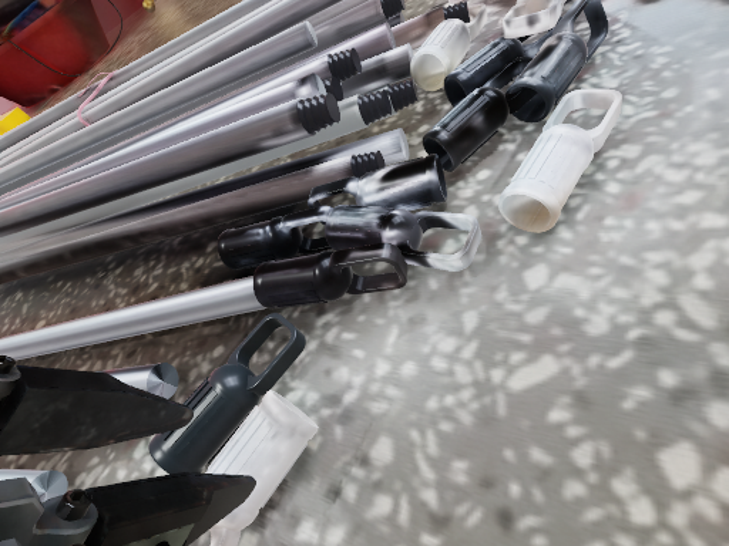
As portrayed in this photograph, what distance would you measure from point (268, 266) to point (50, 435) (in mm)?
118

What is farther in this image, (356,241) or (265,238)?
(265,238)

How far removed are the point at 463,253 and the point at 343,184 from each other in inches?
3.47

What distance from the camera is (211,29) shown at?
430mm

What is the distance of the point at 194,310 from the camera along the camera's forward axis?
229mm

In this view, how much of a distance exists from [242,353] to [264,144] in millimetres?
118

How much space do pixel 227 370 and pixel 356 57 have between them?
21.4 centimetres

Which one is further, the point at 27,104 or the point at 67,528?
the point at 27,104

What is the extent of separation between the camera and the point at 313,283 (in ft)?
0.633

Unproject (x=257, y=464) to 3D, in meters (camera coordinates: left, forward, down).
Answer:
(0.042, 0.146, 0.074)

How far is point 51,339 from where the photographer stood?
0.274m

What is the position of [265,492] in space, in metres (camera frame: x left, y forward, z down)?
(0.039, 0.150, 0.087)

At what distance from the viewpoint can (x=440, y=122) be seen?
219 millimetres

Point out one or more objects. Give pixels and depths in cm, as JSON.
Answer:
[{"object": "loose white hanger", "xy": [523, 199], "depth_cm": 19.1}, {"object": "gray pole", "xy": [131, 319], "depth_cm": 24.6}, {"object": "loose black hanger", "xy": [407, 184], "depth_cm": 20.5}, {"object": "red tub", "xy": [54, 31], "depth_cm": 101.3}]

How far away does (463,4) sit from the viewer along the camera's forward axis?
0.281m

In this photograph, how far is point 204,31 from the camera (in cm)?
43.4

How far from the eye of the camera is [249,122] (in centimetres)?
21.6

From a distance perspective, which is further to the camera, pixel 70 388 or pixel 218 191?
pixel 218 191
